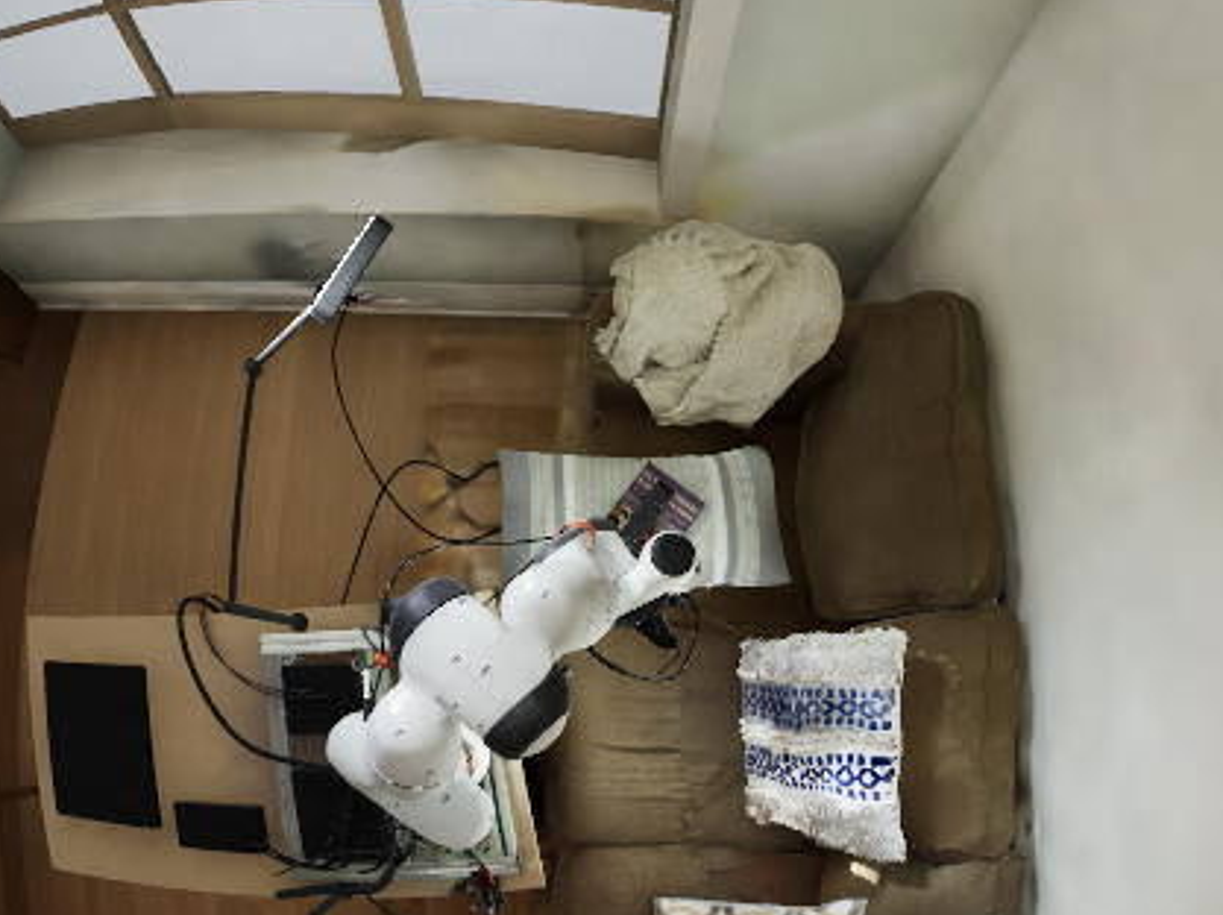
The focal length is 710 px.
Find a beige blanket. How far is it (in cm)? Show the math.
Position in the image: (761, 329)
Edge pixels: (613, 306), (824, 354)
Size in the image = √((824 − 613)² + (354 − 306)²) = 216 px
Physical size ≈ 48.7 cm
Distance = focal length × physical size ÷ size in the image = 710 × 48.7 ÷ 216 = 160.1 cm
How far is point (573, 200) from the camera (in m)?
1.854
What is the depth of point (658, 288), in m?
1.430
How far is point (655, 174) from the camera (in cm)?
190.8
